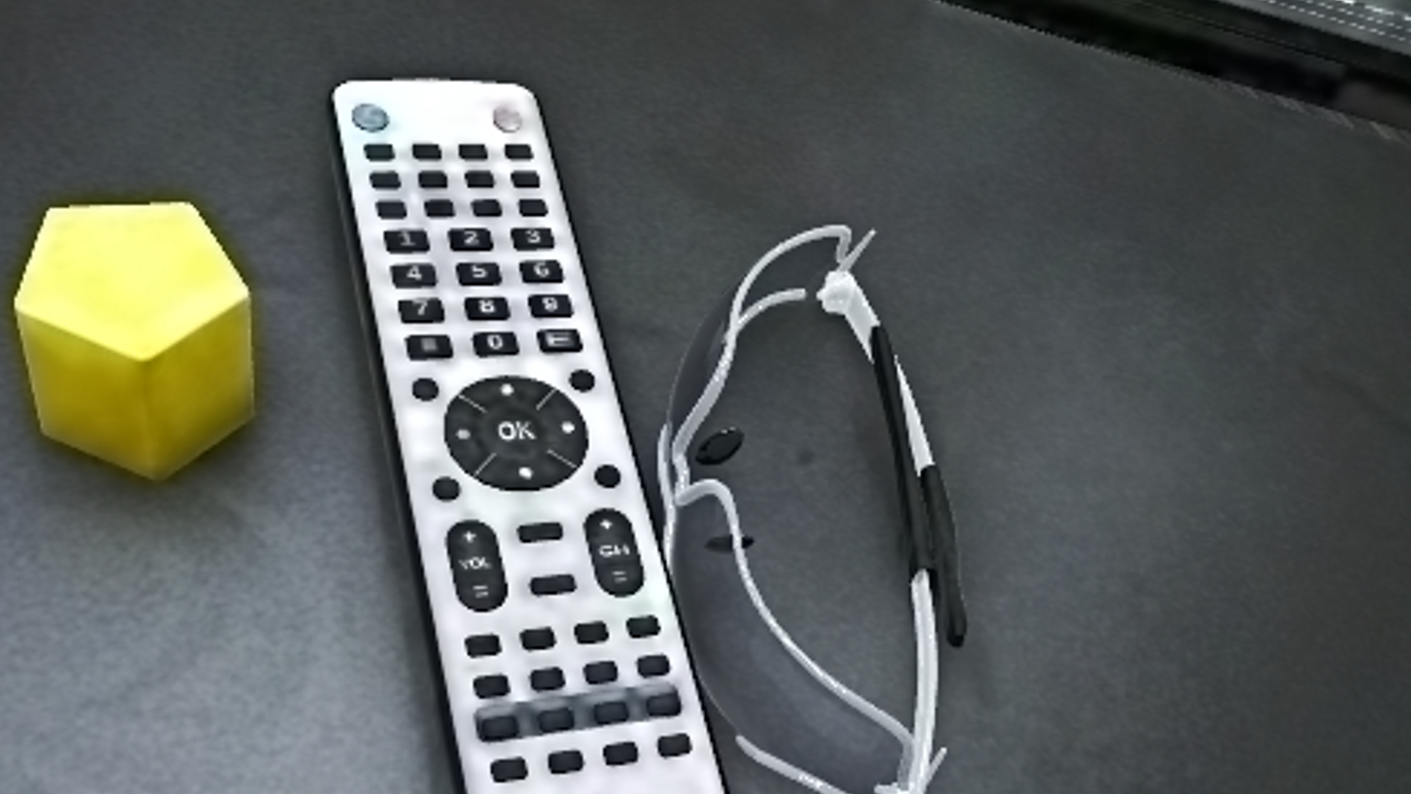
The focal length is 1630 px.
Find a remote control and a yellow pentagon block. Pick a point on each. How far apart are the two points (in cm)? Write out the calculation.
Remote control: at (555, 642), depth ≈ 31.1 cm
Yellow pentagon block: at (139, 350), depth ≈ 30.0 cm
Gap across the image ≈ 9.2 cm
Depth gap = 31.1 - 30.0 = 1.1 cm
Distance = √(gap across the image² + depth gap²) = √(9.2² + 1.1²) = 9.3 cm
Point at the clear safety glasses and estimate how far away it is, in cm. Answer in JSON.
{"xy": [869, 743], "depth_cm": 31.4}
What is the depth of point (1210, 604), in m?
0.393
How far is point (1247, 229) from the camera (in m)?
0.474
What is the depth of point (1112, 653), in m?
0.376
